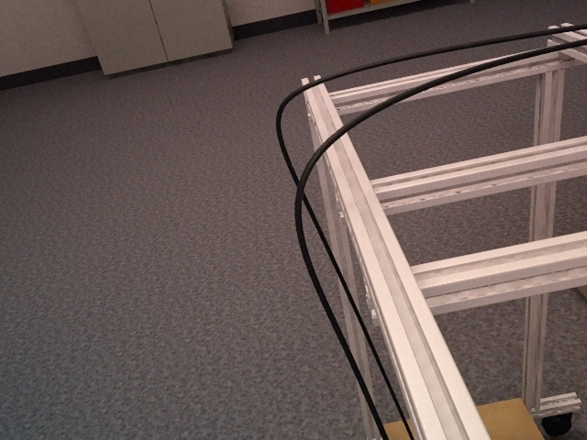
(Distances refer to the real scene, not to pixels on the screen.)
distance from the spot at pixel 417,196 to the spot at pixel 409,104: 194.2 centimetres.
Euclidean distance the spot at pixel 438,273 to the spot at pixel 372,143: 170.4 centimetres.
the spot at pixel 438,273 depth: 27.8 centimetres.
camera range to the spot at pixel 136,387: 111.3 centimetres.
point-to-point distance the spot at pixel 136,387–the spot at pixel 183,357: 11.4 centimetres.
